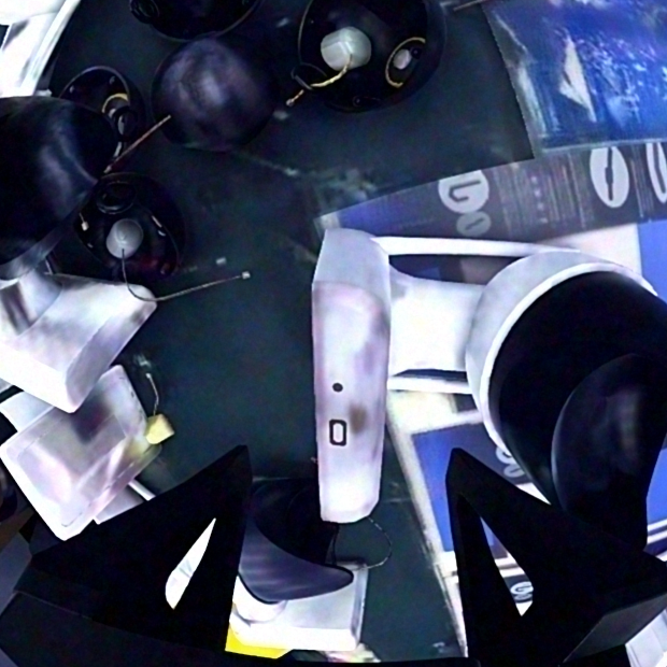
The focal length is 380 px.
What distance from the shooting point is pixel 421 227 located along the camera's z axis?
22.7 centimetres

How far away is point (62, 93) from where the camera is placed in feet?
0.624

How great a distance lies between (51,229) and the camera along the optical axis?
0.169 m

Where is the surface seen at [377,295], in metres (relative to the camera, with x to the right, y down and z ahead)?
(0.013, -0.012, 0.115)

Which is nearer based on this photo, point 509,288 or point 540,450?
point 540,450

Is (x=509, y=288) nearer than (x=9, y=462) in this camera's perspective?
Yes

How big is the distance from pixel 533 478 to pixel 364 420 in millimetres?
86

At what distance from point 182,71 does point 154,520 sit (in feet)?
0.738

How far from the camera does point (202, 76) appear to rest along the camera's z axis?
176 mm

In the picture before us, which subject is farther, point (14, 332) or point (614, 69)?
point (14, 332)

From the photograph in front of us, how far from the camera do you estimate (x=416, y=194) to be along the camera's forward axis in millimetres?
220

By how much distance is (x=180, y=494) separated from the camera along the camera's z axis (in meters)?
0.074

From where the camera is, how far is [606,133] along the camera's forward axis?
175 mm

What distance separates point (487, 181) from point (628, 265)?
112 millimetres

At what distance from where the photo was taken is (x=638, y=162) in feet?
0.574

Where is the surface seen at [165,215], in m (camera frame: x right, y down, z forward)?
(-0.100, -0.072, 0.207)

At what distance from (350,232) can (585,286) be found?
0.129 m
